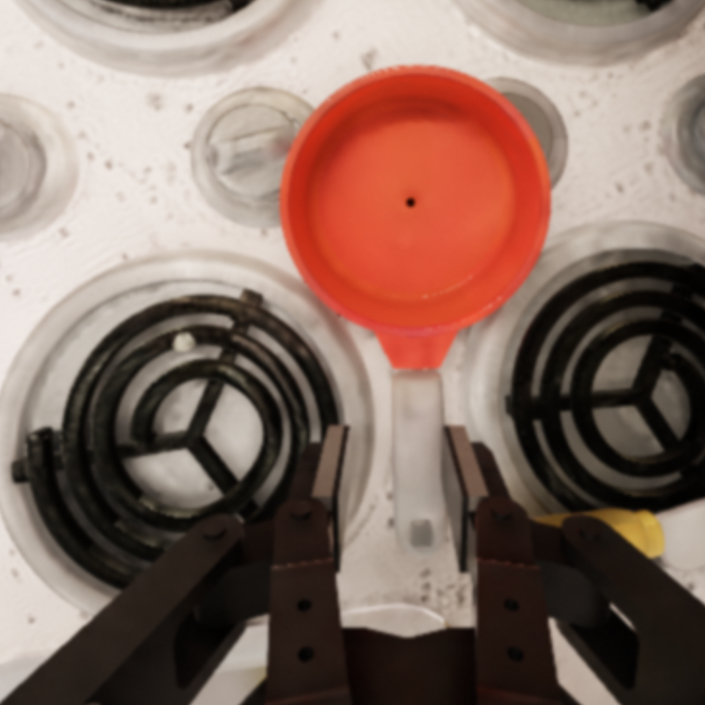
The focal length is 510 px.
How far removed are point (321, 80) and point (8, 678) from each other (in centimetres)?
24.3

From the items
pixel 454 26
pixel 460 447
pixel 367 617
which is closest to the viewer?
pixel 460 447

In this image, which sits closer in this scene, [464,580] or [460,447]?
[460,447]

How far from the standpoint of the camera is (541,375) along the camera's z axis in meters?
0.191

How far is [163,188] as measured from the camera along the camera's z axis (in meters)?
0.188

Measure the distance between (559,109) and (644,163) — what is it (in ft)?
0.139

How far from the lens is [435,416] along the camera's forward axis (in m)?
0.175

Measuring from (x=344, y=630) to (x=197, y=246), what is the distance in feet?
0.454

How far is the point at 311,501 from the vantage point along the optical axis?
0.133 meters

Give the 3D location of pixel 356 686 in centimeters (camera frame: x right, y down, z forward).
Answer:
(0.1, 5.1, 9.3)

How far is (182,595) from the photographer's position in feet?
0.359

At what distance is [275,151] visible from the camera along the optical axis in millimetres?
169

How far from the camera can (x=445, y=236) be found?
0.606ft

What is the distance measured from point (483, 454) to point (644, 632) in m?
0.061

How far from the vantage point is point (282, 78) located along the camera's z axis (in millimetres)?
182

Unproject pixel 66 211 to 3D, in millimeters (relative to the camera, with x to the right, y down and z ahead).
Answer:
(-106, -54, 188)

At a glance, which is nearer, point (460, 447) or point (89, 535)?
point (460, 447)
